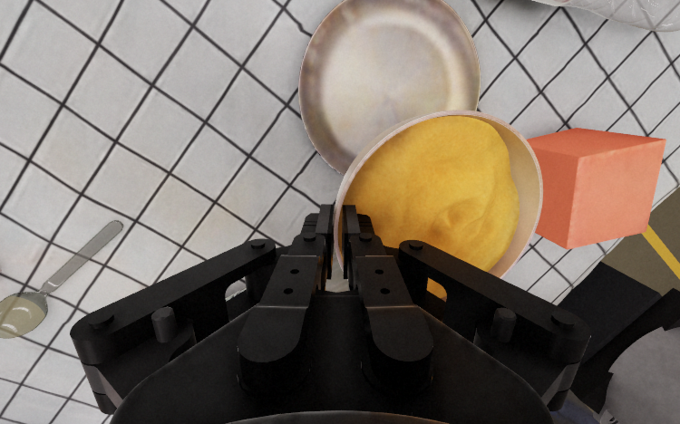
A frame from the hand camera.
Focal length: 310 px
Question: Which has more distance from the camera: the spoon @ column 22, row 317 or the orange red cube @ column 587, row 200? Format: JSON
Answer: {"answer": "spoon"}

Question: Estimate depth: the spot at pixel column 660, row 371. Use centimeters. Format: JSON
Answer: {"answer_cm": 32.1}

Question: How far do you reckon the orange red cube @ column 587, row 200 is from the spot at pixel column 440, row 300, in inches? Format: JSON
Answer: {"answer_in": 6.6}

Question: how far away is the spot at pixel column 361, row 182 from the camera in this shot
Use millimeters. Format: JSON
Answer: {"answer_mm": 154}

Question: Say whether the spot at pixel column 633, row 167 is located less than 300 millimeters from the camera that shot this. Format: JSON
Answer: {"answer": true}

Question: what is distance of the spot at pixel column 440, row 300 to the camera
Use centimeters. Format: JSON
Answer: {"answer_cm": 11.4}

